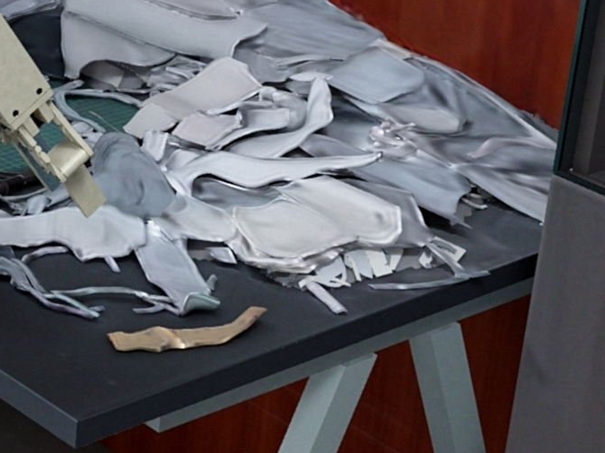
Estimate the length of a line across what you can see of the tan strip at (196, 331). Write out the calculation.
True span ≈ 12.2 cm
Endpoints: (115, 347), (253, 321)
Span in pixels = √((253 − 115)² + (347 − 321)²) = 140 px
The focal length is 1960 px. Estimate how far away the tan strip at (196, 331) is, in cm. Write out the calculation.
Distance = focal length × true span ÷ span in pixels = 1960 × 12.2 ÷ 140 = 170.8 cm
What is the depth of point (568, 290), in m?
1.689
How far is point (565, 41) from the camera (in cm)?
209.0
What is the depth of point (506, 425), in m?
2.281
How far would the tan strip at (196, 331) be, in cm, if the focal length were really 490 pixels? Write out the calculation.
Distance = focal length × true span ÷ span in pixels = 490 × 12.2 ÷ 140 = 42.7 cm
